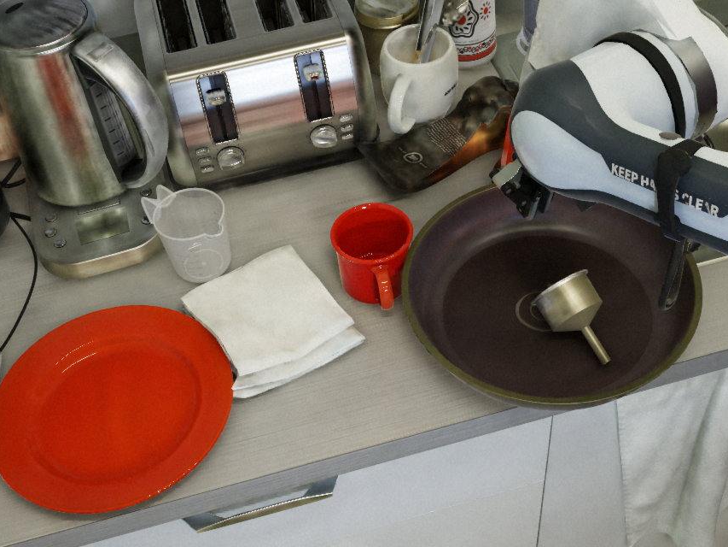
Q1. Depth estimate for the clear plastic cup at <171, 214>, please. Use centimetres. Digits only.
A1. 115.4

Q2. What depth does the camera see the red plate at <149, 394> at, in centimetres? Digits only.
A2. 106.1

Q3. Depth of the white cloth at <271, 324> from the viewer, in centimetres? Digits only.
A3. 108.8

Q4. Which one is closer up, the spot at pixel <133, 198> or the spot at pixel <313, 497>?
A4. spot at pixel <313, 497>

Q5. Determine whether the spot at pixel <580, 522> is positioned farther from the camera than the steel electric kettle at <103, 125>.
A5. Yes.

Q6. distance from camera to the dark food bag at <424, 153>, in centimetres? Digits only.
A6. 125.2

Q7. Report the depth value at the spot at pixel <205, 385>. Use centimetres. Digits only.
A7. 104.9

Q8. The spot at pixel <666, 162> and the spot at pixel <253, 65>: which of them is farther from the lens?
A8. spot at pixel <253, 65>

